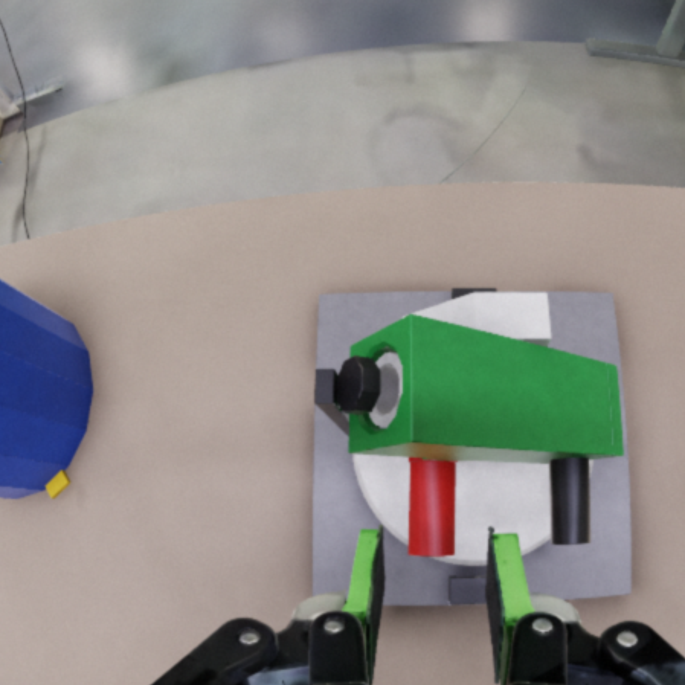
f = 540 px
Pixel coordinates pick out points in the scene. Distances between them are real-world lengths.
The vector from the spot at pixel 135,144 to the spot at pixel 475,218 has a length of 1543 mm.
In this image, the depth of the spot at pixel 476,235 is roughly 318 mm.
The spot at pixel 130,617 lies at roughly 278 mm from the camera.
The camera sees the spot at pixel 173,356 at a depth of 323 mm.
In this image, the depth of the spot at pixel 475,218 is roughly 321 mm.
The distance between the lens and the spot at pixel 135,144 is 1555 mm.
Looking through the camera, the spot at pixel 383,360 is about 156 mm away.
